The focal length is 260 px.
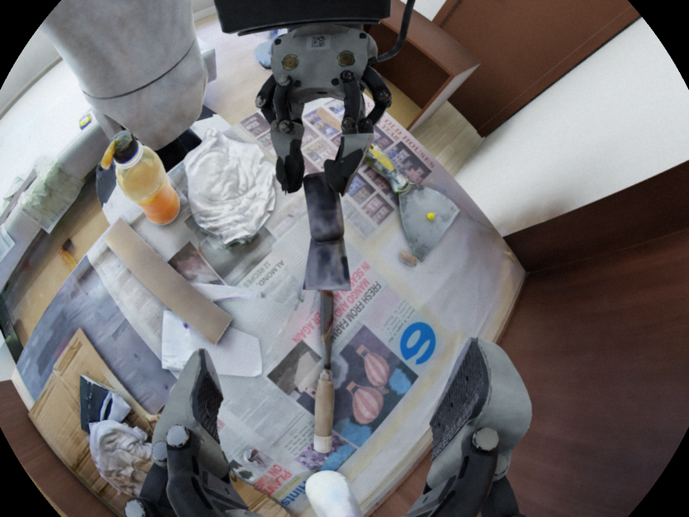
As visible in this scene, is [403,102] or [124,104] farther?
[403,102]

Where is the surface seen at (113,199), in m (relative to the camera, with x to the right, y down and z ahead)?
(-0.820, -0.210, 0.670)

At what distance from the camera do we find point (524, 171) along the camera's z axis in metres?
0.64

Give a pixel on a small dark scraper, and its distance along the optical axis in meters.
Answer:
[324, 201], 0.187 meters

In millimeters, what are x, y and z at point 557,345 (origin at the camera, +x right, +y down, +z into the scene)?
(335, 136, 304)

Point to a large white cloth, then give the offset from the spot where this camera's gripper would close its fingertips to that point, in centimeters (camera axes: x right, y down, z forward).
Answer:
(232, 209), offset (-14.3, -10.4, 21.4)

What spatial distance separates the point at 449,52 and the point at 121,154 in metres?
1.49

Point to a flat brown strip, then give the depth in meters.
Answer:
[202,319], 0.300 meters

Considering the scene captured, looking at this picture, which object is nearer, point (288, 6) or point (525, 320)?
point (288, 6)

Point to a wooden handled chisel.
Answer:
(327, 402)

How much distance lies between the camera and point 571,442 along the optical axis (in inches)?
6.78

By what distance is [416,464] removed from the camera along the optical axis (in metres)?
0.34

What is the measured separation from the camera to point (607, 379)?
18.6 cm

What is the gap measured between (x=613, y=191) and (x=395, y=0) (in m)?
1.68

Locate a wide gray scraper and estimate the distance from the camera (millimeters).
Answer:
[416,218], 431 millimeters

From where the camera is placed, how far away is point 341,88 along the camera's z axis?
0.15m

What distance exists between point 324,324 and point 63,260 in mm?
1426

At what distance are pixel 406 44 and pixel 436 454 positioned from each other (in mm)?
1971

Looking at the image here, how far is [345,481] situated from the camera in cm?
28.1

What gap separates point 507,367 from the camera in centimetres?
6.5

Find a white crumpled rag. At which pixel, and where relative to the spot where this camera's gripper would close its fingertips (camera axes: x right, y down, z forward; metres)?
(122, 444), offset (-0.288, 0.207, 0.085)

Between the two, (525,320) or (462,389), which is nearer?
(462,389)

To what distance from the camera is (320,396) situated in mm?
308
